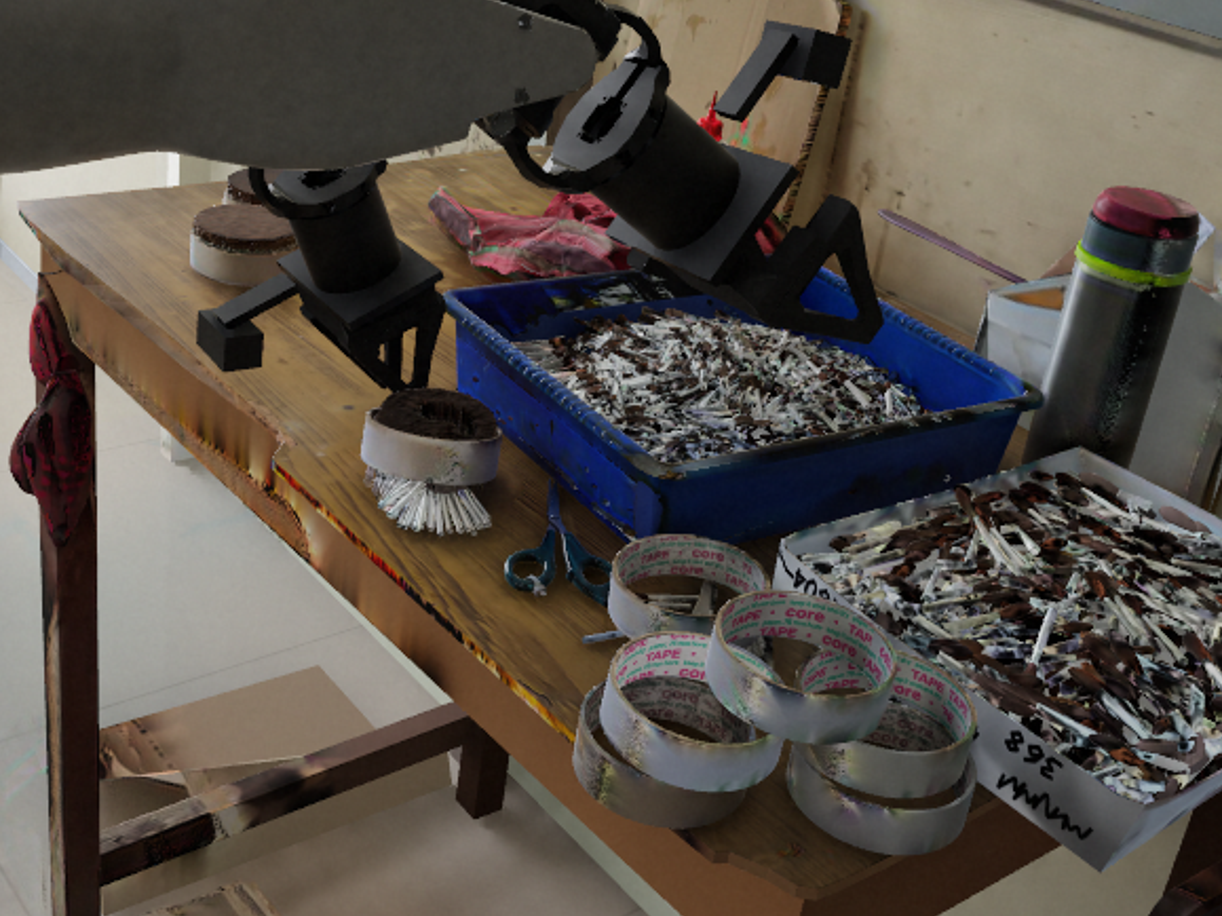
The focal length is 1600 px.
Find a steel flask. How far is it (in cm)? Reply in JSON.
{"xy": [1119, 311], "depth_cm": 98.4}
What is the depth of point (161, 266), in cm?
121.1
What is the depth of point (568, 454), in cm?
95.6
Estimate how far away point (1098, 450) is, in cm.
102.0
